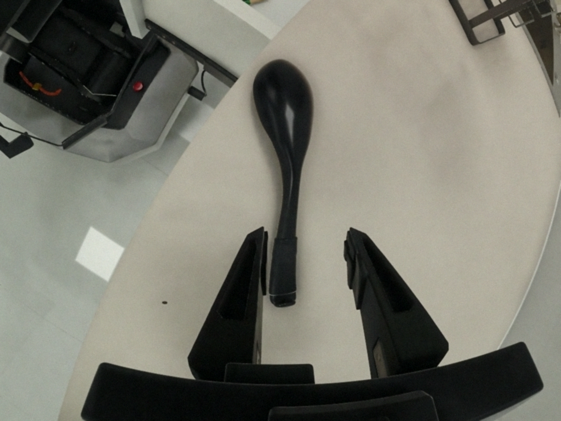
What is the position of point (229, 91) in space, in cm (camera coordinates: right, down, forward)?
(-3.2, -7.4, 15.9)

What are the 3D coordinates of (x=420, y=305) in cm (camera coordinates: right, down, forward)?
(4.4, 3.0, 7.5)

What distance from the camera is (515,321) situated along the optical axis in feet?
1.182

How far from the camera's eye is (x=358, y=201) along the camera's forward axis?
0.200m

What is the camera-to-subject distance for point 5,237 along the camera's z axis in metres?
0.683

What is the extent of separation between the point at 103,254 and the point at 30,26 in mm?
807

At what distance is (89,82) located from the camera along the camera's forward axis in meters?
0.565

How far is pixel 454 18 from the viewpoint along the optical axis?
0.215 metres

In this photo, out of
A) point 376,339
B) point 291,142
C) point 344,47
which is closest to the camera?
point 376,339

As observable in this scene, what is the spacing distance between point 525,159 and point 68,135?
95.5 centimetres

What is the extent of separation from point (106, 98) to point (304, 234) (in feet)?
2.377

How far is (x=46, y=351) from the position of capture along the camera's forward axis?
0.778 meters

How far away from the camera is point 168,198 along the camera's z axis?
15.7 cm

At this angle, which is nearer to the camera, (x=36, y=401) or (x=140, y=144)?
(x=140, y=144)

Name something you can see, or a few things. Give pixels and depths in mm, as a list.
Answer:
- dark gray rack (492, 11): 174 mm
- black spoon (284, 89): 146 mm

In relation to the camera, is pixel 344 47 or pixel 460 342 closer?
pixel 344 47

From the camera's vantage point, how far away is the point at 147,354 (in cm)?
16.4

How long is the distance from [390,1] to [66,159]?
1.019 metres
